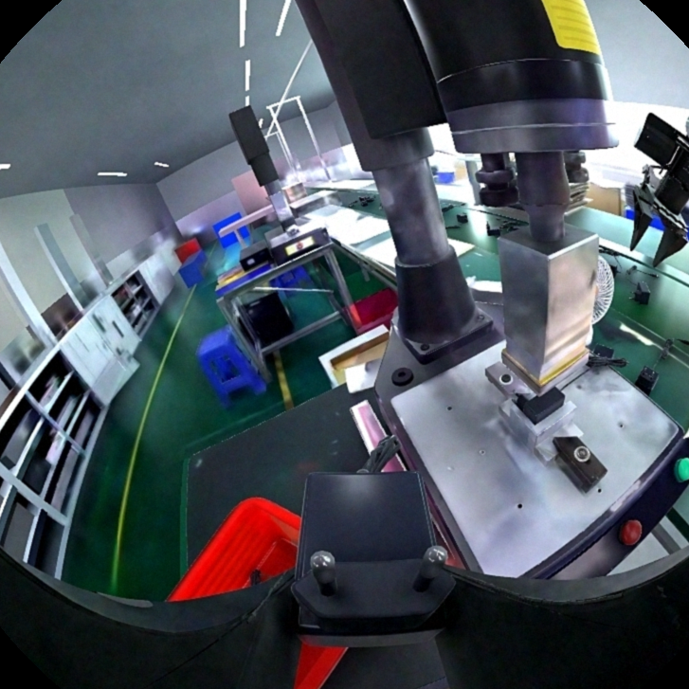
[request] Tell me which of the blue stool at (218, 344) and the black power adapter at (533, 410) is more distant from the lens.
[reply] blue stool
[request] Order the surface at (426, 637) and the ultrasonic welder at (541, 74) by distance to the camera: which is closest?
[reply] surface at (426, 637)
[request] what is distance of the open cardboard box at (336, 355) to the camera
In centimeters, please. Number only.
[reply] 109.3
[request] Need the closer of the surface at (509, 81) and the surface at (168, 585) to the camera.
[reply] surface at (509, 81)
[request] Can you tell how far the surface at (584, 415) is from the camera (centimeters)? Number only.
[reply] 33.9
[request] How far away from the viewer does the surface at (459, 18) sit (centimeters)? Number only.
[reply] 10.0
